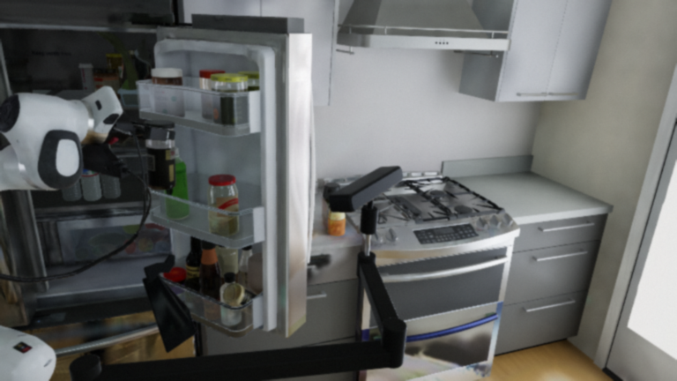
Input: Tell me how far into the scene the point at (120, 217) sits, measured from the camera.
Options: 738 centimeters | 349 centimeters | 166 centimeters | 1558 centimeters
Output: 166 centimeters
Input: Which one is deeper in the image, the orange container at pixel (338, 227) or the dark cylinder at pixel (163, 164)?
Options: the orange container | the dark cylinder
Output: the orange container
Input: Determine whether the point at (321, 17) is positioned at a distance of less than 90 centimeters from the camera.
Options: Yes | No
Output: No
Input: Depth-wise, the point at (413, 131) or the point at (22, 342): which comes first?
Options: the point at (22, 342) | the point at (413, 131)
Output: the point at (22, 342)
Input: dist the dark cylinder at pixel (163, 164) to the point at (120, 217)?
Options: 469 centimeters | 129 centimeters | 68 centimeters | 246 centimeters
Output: 68 centimeters
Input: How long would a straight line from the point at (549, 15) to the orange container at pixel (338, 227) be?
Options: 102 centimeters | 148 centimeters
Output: 148 centimeters
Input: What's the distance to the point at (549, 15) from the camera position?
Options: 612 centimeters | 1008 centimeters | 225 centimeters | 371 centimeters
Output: 225 centimeters
